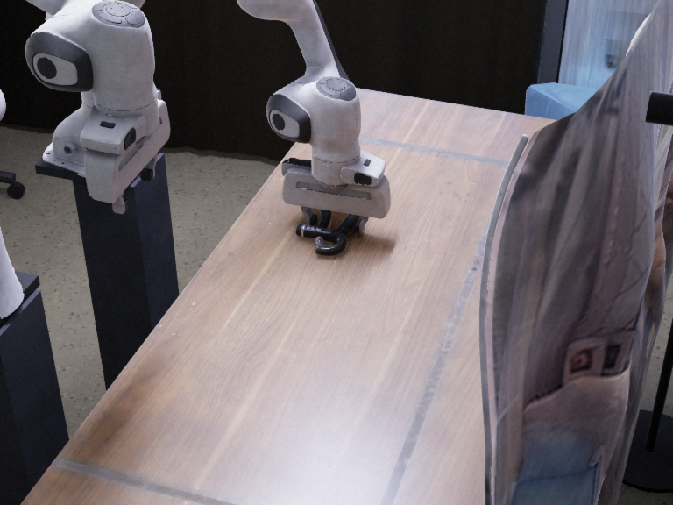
Estimate how far from the lens the black grip strengthener located at x=326, y=219 is. (in cm) Roughly is fine. Don't use digits.

Two hundred twelve centimetres

Estimate how far from the lens the point at x=65, y=323 is. (in cm) Roughly is fine. Don't use digits.

Three hundred twenty-nine centimetres

How far away from the viewer does the point at x=596, y=347 sit, in cm? Roughly is fine. Don't use digits.

One hundred seven centimetres

I want to know how far the point at x=557, y=381 is from the camera. (in cm) Roughly is fine. Don't use digits.

One hundred eight centimetres

Is the point at x=577, y=59 set back farther from the camera than the point at x=329, y=206? Reply YES or NO.

YES

Tell me how far into the scene the point at x=671, y=449 sits, measured from the camera. (in cm) Roughly is fine. Don't use digits.

Two hundred eighty-six centimetres

